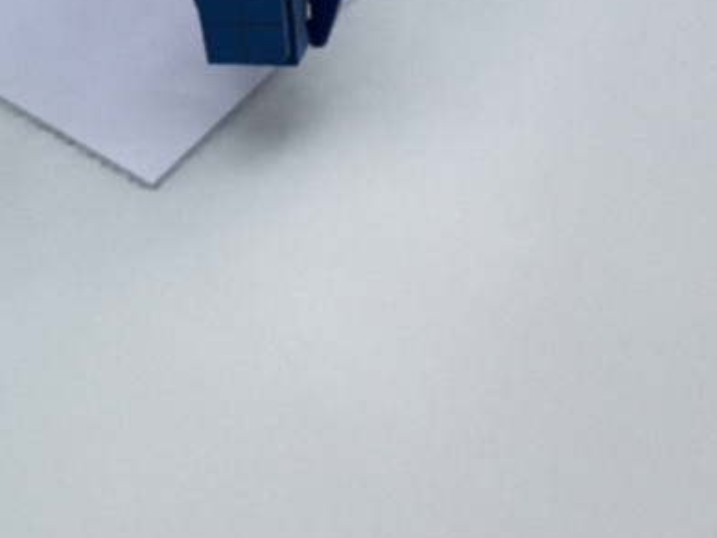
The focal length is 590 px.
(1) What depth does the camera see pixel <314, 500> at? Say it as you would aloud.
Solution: one hundred fifty-three millimetres
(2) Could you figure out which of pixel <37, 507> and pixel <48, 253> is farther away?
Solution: pixel <48, 253>
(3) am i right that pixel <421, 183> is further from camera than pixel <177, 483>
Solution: yes
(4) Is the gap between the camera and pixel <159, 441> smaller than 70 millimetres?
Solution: no
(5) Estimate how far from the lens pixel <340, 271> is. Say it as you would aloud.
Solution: one hundred eighty-nine millimetres
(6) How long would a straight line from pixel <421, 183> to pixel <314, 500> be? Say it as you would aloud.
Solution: one hundred fourteen millimetres
